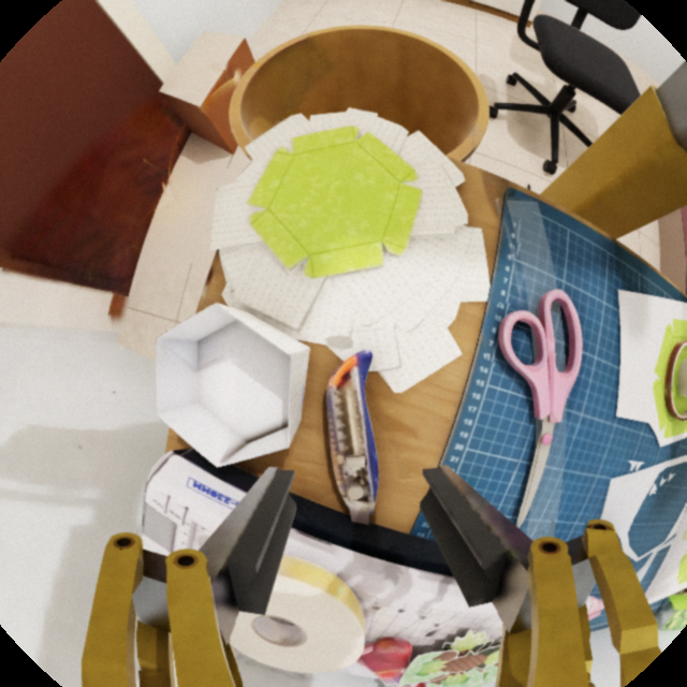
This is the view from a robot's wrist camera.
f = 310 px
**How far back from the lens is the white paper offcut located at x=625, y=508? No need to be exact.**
0.19 metres

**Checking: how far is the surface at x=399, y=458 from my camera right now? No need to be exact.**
0.21 metres

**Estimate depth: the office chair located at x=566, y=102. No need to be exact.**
0.70 metres

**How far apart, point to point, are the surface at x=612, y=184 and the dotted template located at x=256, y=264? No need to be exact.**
0.63 metres

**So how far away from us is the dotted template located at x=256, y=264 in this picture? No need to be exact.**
0.22 metres

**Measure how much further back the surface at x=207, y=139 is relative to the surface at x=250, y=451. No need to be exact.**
0.80 metres

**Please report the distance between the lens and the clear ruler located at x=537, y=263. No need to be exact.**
0.20 metres

